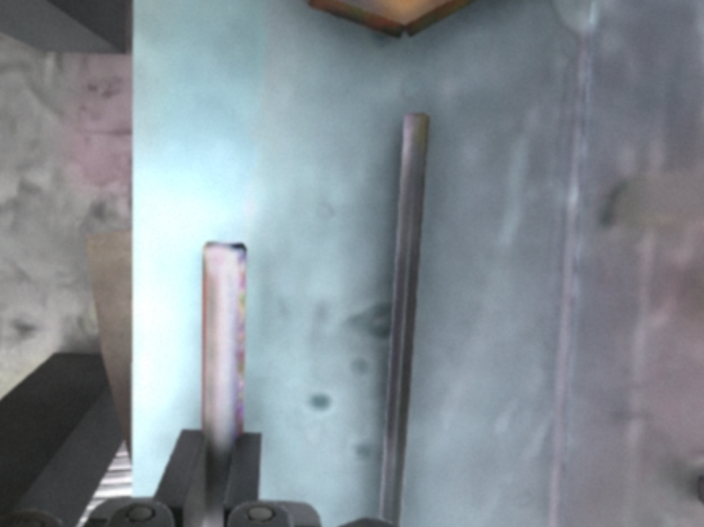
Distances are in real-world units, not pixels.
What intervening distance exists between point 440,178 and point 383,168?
1.5 centimetres

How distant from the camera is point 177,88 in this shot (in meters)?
0.150

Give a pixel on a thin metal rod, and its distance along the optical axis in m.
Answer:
[396, 441], 0.166 m

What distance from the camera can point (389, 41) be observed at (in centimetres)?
15.5

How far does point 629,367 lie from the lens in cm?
17.7

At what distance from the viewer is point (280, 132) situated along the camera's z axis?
0.155 meters

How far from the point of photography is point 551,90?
162 mm

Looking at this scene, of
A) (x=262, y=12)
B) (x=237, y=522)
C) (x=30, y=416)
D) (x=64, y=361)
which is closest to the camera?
(x=237, y=522)

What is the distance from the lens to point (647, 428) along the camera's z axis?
181 mm

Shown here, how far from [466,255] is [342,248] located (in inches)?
1.30

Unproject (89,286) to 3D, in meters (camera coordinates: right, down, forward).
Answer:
(-0.443, 0.038, 0.987)

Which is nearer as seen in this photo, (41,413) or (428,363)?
(428,363)

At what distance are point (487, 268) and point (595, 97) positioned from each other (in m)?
0.050

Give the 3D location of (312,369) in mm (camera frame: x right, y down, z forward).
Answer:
(-11, 29, 167)

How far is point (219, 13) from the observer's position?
0.487ft

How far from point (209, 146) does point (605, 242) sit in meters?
0.107

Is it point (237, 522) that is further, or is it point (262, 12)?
point (262, 12)

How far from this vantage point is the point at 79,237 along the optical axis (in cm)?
97.3
